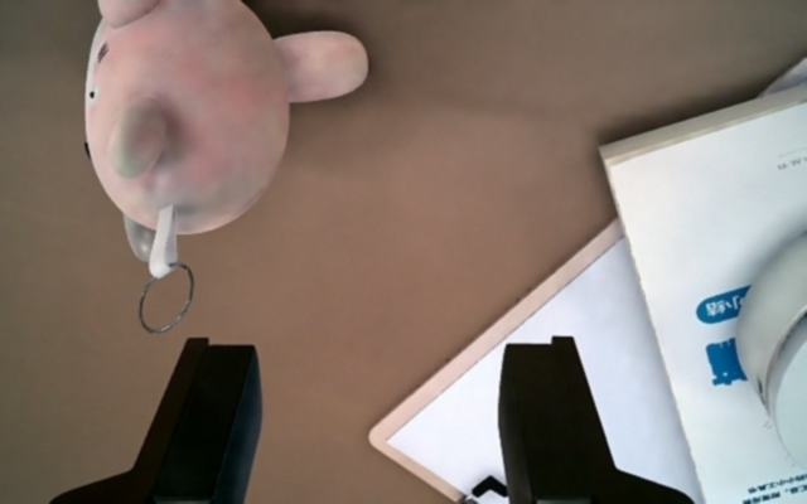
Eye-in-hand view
How far must the jaws travel forward to reach the level of the pink plush toy located at [148, 122], in cm?
Answer: Something like 6.7 centimeters.
How far forward is the point at [505, 500], measured from the fingertips along where the gripper points, in cm?
Answer: 16.7 centimeters or so.
What is the projected distance from the fingertips to the point at [112, 452] along the approach direction, in cm?
Answer: Estimated 17.7 centimeters.
